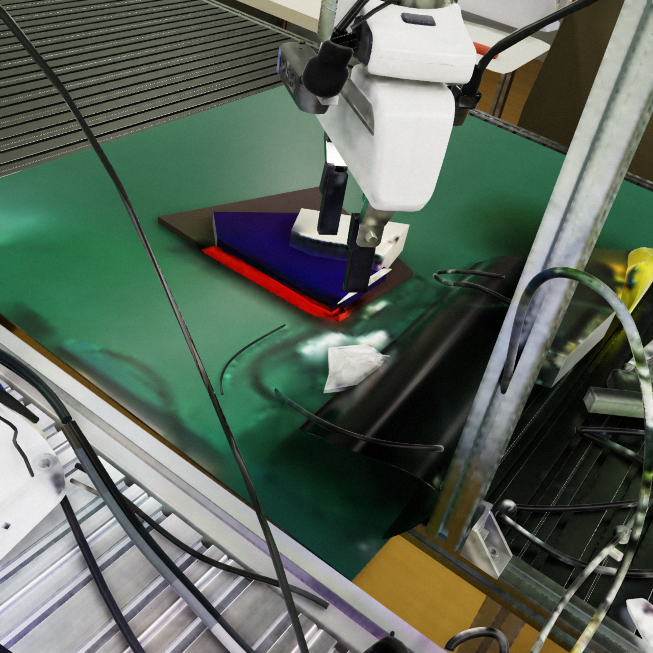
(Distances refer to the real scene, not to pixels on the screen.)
The segment joining point <581, 442> and point <447, 142> has a length of 41.6 cm.
Comparing point <447, 142> with point <581, 442>, the object at greater depth is point <581, 442>.
Along the camera's viewing axis, point <92, 221> is 90.3 cm out.
In camera coordinates, point <502, 20> has a depth of 182.3 cm.
Seen from the camera, of point <184, 443> and point <205, 2> the further one is point <205, 2>.
From the viewpoint of this photo, point <384, 61> is 42.1 cm away.
